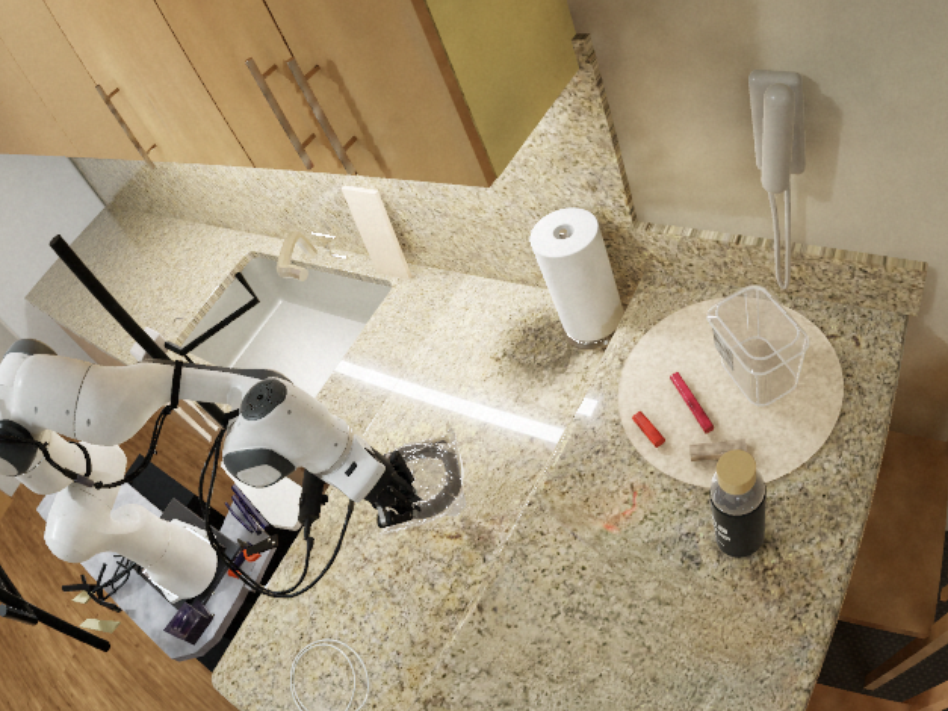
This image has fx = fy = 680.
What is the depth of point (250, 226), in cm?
203.8
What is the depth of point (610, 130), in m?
1.093
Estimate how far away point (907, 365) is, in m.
1.190
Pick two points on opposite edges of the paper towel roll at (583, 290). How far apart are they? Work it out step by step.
Real size ~ 27.6 cm
Endpoints: (556, 210), (599, 338)
Size in pixels = sqrt((599 - 556)**2 + (338 - 210)**2) = 135 px
